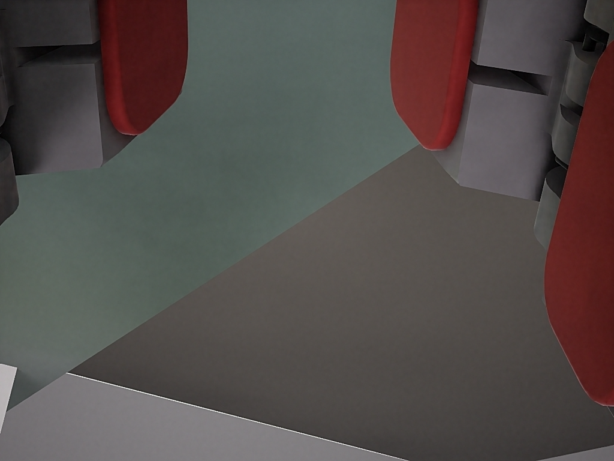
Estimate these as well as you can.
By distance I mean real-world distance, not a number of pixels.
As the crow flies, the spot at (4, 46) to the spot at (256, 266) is 1.8 m.
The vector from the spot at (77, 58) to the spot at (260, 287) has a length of 1.9 m.
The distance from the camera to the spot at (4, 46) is 0.1 m.
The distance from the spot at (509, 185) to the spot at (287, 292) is 1.9 m.
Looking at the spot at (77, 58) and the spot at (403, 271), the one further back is the spot at (403, 271).
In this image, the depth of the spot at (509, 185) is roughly 0.1 m.
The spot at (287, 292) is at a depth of 2.0 m.
